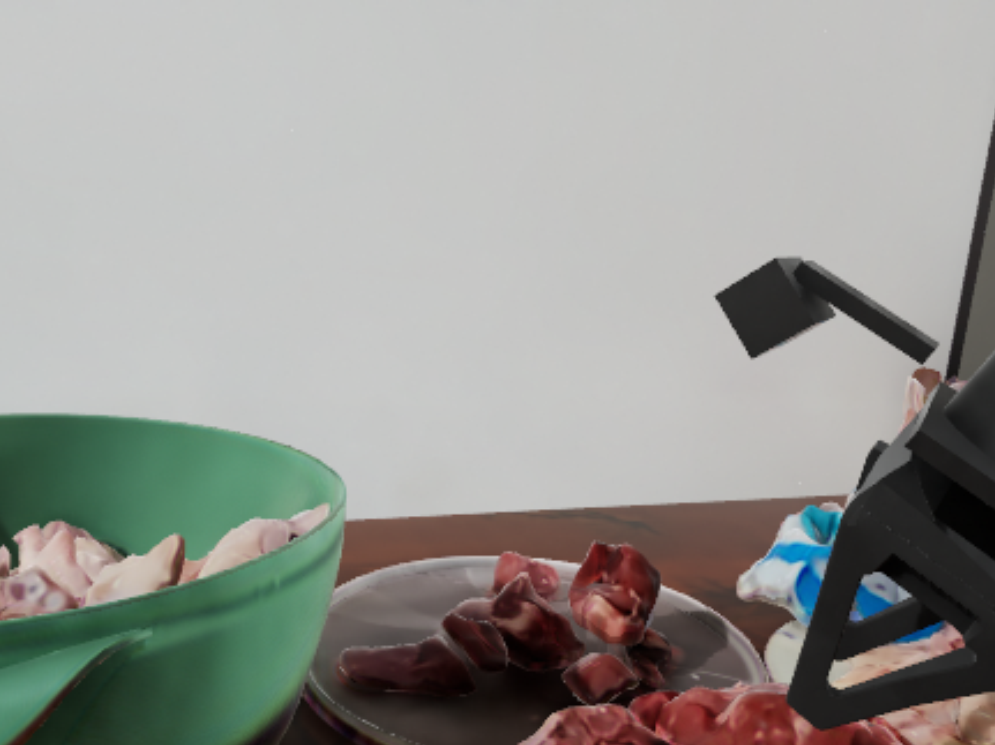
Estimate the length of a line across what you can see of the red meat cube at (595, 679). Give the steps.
Physical size ≈ 3.2 cm
Endpoints: (572, 693), (623, 663)
Size in pixels = √((623 − 572)² + (693 − 663)²) = 59 px
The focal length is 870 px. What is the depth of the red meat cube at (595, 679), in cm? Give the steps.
Distance = focal length × physical size / size in pixels = 870 × 3.2 / 59 = 47.2 cm
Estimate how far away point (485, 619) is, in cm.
49.8
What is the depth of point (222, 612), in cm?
28.2
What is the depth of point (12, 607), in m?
0.307
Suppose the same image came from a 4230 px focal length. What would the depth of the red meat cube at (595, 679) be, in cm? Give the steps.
Distance = focal length × physical size / size in pixels = 4230 × 3.2 / 59 = 229.4 cm
